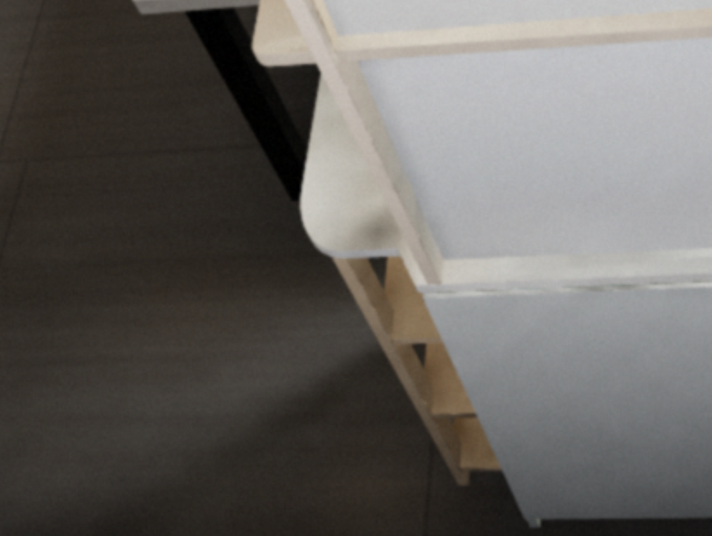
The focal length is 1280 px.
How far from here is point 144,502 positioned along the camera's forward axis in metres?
1.52

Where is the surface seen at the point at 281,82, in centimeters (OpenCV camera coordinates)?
(-10.2, -25.6, 177.4)

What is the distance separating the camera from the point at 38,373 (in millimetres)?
1643

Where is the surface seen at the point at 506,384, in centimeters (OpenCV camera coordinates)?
(12.3, 9.4, 104.6)

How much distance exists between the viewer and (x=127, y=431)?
5.154 ft

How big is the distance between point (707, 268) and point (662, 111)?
0.17m

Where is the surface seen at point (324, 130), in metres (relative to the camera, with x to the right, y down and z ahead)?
(-0.024, -0.107, 1.006)

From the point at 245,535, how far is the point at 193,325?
283 mm

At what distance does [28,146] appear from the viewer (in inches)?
72.13

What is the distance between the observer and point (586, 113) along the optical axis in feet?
2.46

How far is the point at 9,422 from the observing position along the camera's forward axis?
162.0 centimetres

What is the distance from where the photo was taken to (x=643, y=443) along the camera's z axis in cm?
113.3

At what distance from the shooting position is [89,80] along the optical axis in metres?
1.86

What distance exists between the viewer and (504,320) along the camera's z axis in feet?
3.10
